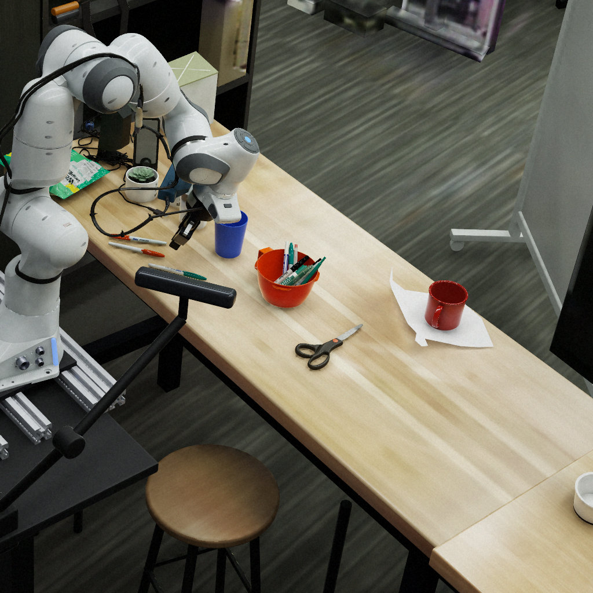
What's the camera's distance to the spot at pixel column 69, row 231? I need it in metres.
2.57
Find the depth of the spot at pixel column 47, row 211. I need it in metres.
2.59
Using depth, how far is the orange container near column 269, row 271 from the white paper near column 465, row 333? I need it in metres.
0.46
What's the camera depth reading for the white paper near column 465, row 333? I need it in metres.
3.01
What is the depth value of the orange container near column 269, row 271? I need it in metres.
3.06
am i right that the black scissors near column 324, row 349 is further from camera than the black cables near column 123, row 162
No.
